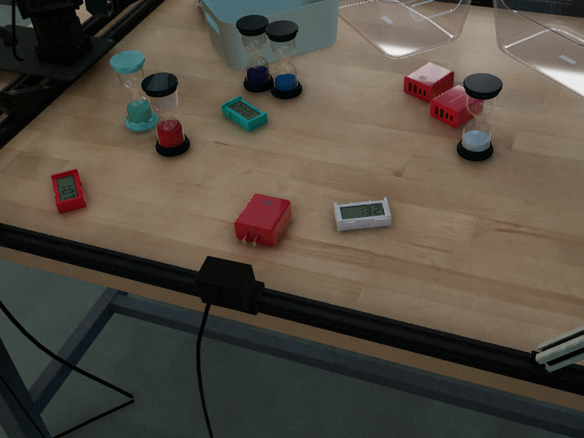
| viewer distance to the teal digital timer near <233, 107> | 1.05 m |
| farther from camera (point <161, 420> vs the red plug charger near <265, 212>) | Point <161, 420> |
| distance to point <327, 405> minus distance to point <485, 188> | 0.68 m |
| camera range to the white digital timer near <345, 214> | 0.86 m |
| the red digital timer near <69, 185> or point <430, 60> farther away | Point <430, 60> |
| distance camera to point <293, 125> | 1.03 m |
